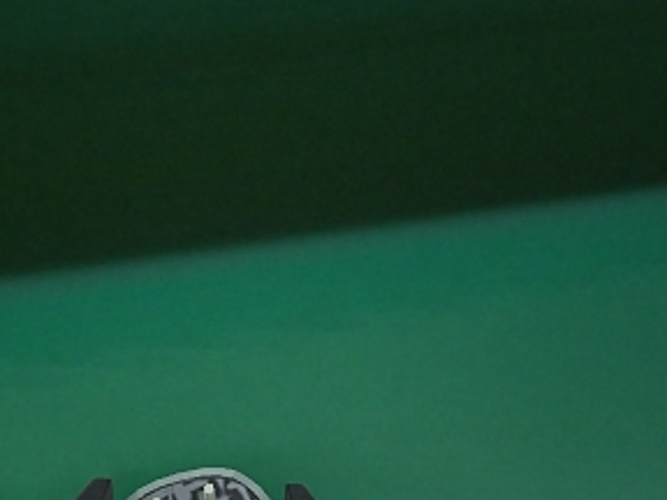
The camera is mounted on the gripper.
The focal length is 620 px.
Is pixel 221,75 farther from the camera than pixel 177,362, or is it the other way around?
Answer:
Pixel 221,75.
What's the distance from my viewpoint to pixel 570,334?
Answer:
Roughly 6.8 inches.
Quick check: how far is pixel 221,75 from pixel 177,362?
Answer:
Roughly 3.7 inches.
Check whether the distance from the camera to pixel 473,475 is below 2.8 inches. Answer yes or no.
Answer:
No.
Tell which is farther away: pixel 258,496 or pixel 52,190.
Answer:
Pixel 52,190.
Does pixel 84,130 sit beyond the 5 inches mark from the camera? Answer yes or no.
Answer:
Yes.
